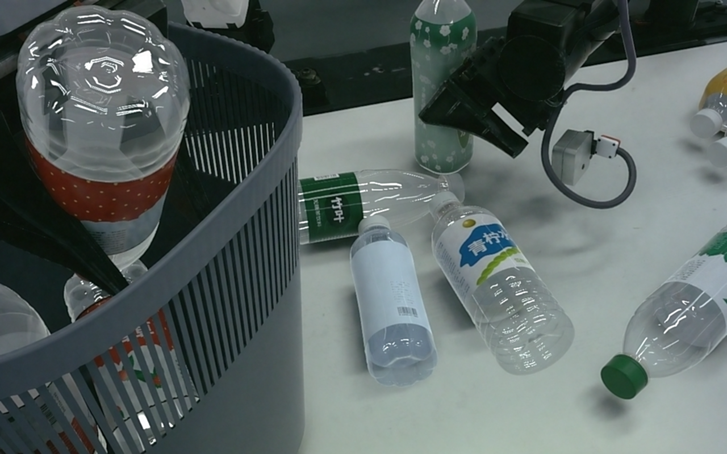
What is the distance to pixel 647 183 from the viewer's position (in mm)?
756

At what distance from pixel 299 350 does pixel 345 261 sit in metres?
0.232

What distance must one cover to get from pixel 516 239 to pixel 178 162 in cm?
43.0

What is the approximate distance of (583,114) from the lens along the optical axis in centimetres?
85.5

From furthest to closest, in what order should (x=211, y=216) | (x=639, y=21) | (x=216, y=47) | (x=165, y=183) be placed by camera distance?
(x=639, y=21) > (x=216, y=47) > (x=165, y=183) > (x=211, y=216)

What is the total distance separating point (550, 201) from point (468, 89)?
0.165 meters

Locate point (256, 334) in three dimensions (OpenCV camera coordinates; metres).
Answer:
(-0.057, 0.057, 0.365)

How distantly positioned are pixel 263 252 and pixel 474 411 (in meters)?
0.289

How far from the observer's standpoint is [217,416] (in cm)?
35.8

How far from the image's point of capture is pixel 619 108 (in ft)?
2.831

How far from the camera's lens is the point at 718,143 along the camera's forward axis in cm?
73.1

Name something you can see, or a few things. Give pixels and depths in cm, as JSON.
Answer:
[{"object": "pale blue plastic bottle", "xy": [404, 360], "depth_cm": 54.9}, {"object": "clear plastic bottle", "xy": [111, 177], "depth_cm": 27.5}, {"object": "grey bin", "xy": [247, 296], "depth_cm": 33.8}]

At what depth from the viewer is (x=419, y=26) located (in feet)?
2.184

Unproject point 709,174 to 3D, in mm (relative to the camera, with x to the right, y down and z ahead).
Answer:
(383, -58, 764)

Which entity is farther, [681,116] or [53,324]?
[681,116]

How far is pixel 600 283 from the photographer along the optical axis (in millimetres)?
649

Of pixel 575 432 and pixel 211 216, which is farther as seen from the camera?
pixel 575 432

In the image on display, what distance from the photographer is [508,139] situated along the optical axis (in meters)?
0.659
